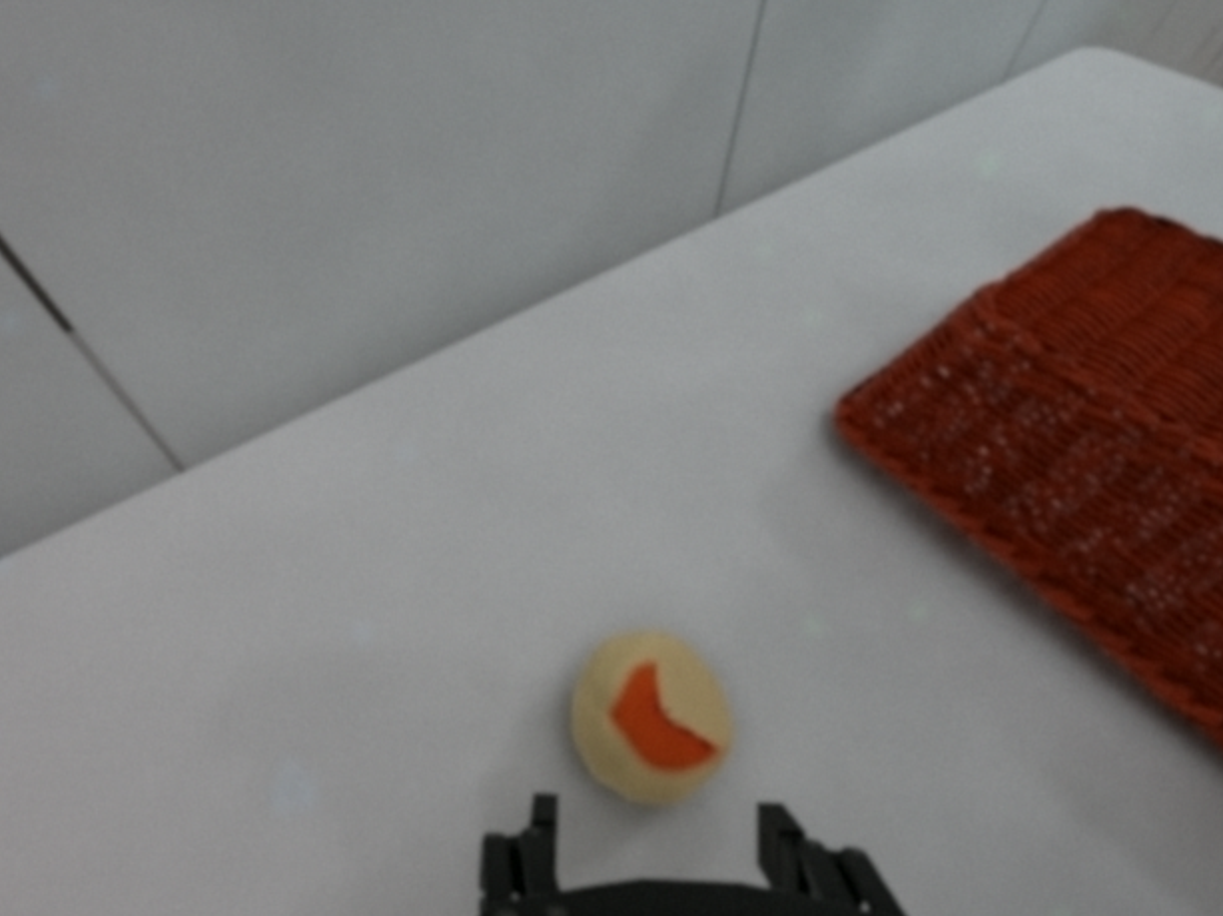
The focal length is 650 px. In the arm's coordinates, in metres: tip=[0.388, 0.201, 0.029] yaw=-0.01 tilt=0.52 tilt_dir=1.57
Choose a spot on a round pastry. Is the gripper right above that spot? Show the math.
Round pastry: at (661, 691)
Where the gripper would land: (638, 851)
Offset right in the image ≈ 0.005 m
Offset up in the image ≈ 0.042 m
Image right, in the arm's axes = (cos(yaw), sin(yaw)) = (cos(-0.01), sin(-0.01)) = (1.000, -0.010)
Image up, in the arm's axes = (-sin(yaw), cos(yaw)) = (0.010, 1.000)
Move = offset right × image right + offset up × image up = 0.005 × (1.000, -0.010) + 0.042 × (0.010, 1.000) = (0.005, 0.042) m
Goal = tip + move = (0.388, 0.201) + (0.005, 0.042) = (0.393, 0.243) m
Distance to move = √(0.005² + 0.042²) = 0.042 m
Lined up (within 0.02 m)? 0.042 ≥ 0.02, so no
